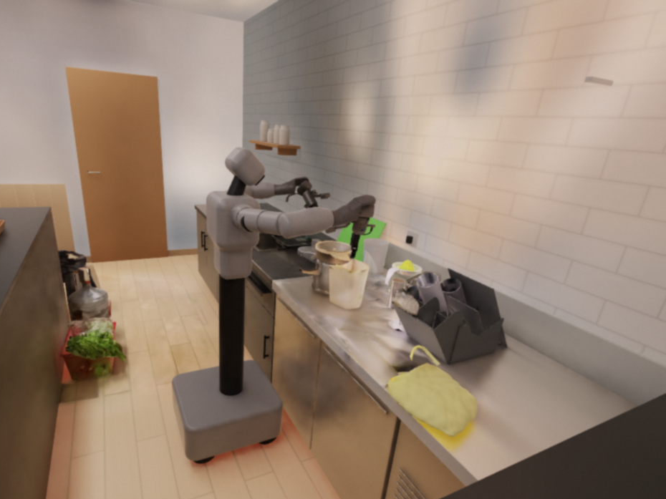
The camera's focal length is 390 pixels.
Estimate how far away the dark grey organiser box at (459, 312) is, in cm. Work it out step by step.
True size ≈ 36.8 cm
Endpoints: (405, 331), (496, 300)
Size in the image = √((496 - 405)² + (331 - 300)²) = 96 px
Depth = focal length · true size / size in the image = 390 · 36.8 / 96 = 149.5 cm
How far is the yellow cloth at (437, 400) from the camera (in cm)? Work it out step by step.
True size ≈ 23.4 cm
Endpoints: (405, 373), (466, 425)
Size in the image = √((466 - 405)² + (425 - 373)²) = 80 px
Depth = focal length · true size / size in the image = 390 · 23.4 / 80 = 114.1 cm
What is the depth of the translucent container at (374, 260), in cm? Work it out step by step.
True size ≈ 23.1 cm
Endpoints: (374, 274), (376, 238)
Size in the image = √((376 - 374)² + (274 - 238)²) = 36 px
Depth = focal length · true size / size in the image = 390 · 23.1 / 36 = 250.2 cm
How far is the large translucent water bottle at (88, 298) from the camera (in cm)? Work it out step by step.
True size ≈ 36.7 cm
Endpoints: (86, 267), (90, 318)
Size in the image = √((90 - 86)² + (318 - 267)²) = 51 px
Depth = focal length · true size / size in the image = 390 · 36.7 / 51 = 280.6 cm
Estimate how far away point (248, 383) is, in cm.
217.9
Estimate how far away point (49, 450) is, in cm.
190.6
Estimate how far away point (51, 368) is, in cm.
221.1
